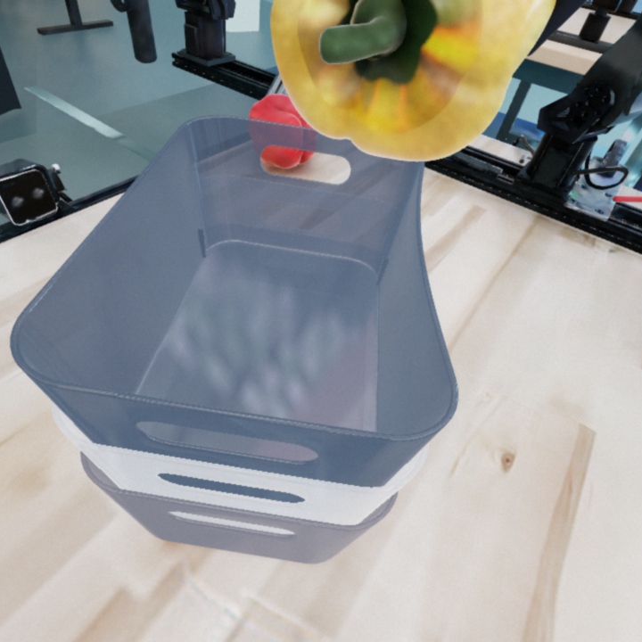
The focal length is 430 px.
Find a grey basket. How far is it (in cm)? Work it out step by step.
Pixel: (308, 541)
Opposite edges: (108, 496), (369, 529)
Span in pixels = sqrt((369 - 108)^2 + (529 - 496)^2) = 263 px
Physical span ≈ 10.6 cm
Distance = focal length * physical span / span in pixels = 430 * 10.6 / 263 = 17.3 cm
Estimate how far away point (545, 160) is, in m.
0.505
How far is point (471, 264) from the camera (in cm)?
44.6
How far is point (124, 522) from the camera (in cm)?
23.8
